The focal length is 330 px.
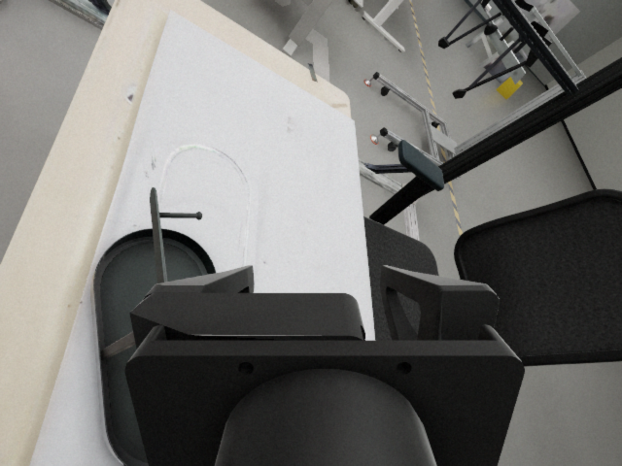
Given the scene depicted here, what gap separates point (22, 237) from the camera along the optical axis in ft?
1.34

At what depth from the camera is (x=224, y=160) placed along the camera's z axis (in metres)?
0.61

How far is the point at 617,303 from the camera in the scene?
2.904 ft

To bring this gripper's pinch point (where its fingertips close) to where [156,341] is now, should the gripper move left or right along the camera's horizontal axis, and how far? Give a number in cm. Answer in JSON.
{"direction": "left", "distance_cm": 4.4}

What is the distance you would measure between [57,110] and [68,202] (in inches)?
34.73

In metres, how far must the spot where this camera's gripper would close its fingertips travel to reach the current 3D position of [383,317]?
0.86

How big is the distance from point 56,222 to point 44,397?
0.687 ft

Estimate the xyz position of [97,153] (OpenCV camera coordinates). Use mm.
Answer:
(-319, -118, 499)

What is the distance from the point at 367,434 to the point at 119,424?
0.42 meters

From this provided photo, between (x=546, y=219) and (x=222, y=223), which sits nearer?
(x=222, y=223)

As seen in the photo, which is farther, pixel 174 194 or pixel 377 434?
pixel 174 194

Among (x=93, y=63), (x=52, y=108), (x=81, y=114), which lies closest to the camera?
(x=81, y=114)

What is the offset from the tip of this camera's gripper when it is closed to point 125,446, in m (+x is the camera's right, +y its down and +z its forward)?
(-0.210, 0.214, 0.183)

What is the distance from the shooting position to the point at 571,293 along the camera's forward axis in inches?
37.96

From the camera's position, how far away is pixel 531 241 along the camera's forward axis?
3.510 ft

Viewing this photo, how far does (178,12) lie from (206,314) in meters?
0.82

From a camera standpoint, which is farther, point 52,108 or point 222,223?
point 52,108

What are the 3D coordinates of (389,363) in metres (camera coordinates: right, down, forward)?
(0.020, 0.033, 0.084)

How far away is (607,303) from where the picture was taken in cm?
90.0

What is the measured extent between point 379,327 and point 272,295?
0.92 m

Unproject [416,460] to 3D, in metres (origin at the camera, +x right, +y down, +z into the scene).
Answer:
(0.022, 0.048, 0.070)

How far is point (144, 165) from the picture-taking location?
514mm

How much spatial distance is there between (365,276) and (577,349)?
647mm

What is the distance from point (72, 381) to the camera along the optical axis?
36.9cm

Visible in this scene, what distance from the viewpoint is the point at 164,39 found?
63.2 centimetres

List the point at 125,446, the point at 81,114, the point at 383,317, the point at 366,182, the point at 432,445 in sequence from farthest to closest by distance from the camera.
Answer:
the point at 366,182 → the point at 383,317 → the point at 81,114 → the point at 125,446 → the point at 432,445

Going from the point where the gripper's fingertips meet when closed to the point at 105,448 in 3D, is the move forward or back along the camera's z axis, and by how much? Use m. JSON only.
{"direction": "forward", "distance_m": 0.175}
